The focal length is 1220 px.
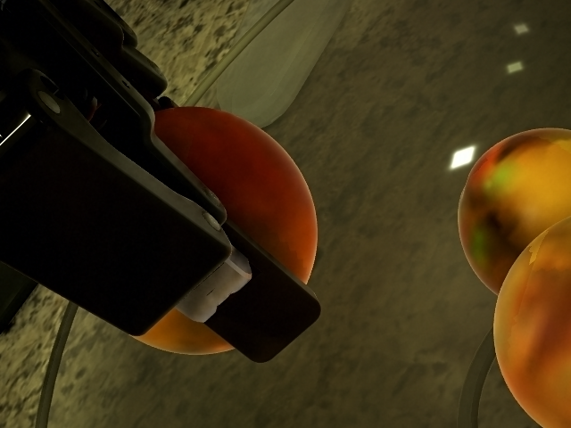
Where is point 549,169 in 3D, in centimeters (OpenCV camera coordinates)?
(7.8, -1.3, 36.1)

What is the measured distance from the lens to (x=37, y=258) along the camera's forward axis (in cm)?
22.2

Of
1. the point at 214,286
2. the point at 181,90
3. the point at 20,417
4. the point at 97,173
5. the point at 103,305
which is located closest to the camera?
the point at 97,173

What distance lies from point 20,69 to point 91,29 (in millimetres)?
60

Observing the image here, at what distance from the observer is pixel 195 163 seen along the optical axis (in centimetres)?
28.1

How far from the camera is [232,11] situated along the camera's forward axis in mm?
721

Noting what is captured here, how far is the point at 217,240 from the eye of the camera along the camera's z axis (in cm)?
24.0

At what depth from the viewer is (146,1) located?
2.668 ft

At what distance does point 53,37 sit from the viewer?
9.78 inches

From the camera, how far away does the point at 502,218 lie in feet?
1.192

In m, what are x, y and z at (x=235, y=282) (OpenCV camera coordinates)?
(-0.011, 0.015, 0.264)

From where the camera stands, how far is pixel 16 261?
0.221 metres

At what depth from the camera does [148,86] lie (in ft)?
1.033

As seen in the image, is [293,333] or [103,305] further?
[293,333]

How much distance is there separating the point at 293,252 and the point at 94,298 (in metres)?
0.068

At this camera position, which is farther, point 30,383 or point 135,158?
point 30,383

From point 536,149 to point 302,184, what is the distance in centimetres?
9.9

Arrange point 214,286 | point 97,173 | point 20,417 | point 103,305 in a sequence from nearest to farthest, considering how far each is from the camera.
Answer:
point 97,173
point 103,305
point 214,286
point 20,417

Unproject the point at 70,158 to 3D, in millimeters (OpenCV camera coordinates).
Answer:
(-37, -10, 211)

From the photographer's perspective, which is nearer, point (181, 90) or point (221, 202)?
point (221, 202)

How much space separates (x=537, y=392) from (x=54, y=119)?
16.4 cm

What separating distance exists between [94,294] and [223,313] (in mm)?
53

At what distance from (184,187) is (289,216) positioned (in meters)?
0.038
